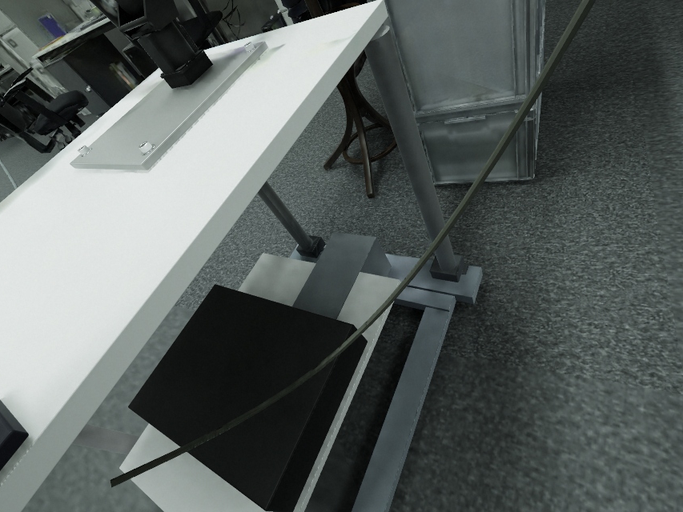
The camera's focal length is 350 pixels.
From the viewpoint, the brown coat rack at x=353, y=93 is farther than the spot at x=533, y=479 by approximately 0.650 metres.
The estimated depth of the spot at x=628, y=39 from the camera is 1.373 metres.
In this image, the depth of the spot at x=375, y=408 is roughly 0.923 metres.
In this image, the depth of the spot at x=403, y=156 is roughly 0.671 metres.
